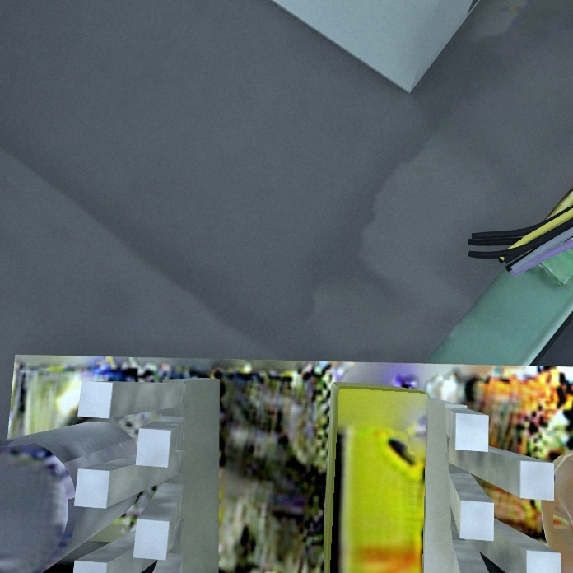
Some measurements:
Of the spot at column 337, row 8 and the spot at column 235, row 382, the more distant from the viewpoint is the spot at column 337, row 8.
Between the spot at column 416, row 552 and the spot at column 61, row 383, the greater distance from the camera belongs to the spot at column 61, row 383.
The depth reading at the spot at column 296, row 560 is 12.5 cm.
